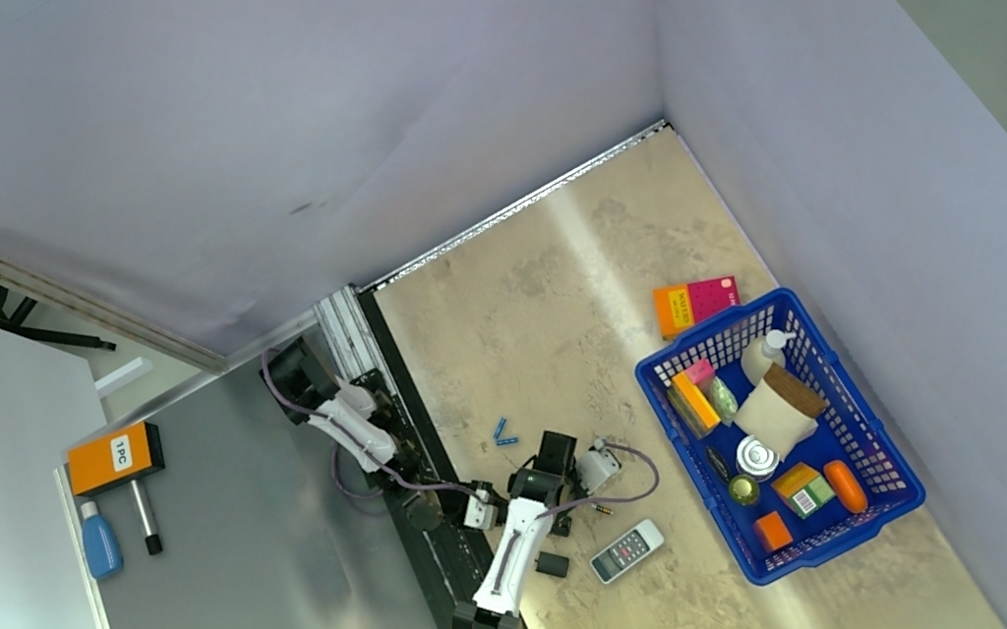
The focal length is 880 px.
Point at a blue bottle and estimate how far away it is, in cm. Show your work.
Location: (104, 552)
Endpoints: (89, 502), (107, 575)
Span in the image = √((107 − 89)² + (575 − 502)²) = 75 px
Physical span ≈ 15.8 cm
Depth = focal length × physical span ÷ span in the image = 880 × 15.8 ÷ 75 = 185.4 cm
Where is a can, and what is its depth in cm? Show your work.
Location: (753, 460)
Endpoints: (737, 450), (774, 468)
Span in the image = √((774 − 737)² + (468 − 450)²) = 41 px
Physical span ≈ 6.6 cm
Depth = focal length × physical span ÷ span in the image = 880 × 6.6 ÷ 41 = 141.7 cm
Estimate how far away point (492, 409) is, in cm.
171.9
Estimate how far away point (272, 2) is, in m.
1.13
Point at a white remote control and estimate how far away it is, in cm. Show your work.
Location: (626, 543)
Endpoints: (596, 573), (657, 528)
Span in the image = √((657 − 596)² + (573 − 528)²) = 76 px
Physical span ≈ 13.4 cm
Depth = focal length × physical span ÷ span in the image = 880 × 13.4 ÷ 76 = 155.2 cm
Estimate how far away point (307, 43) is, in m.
1.22
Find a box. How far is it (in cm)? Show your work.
Location: (94, 470)
Endpoints: (70, 477), (161, 442)
Span in the image = √((161 − 70)² + (477 − 442)²) = 97 px
Physical span ≈ 19.1 cm
Depth = focal length × physical span ÷ span in the image = 880 × 19.1 ÷ 97 = 173.3 cm
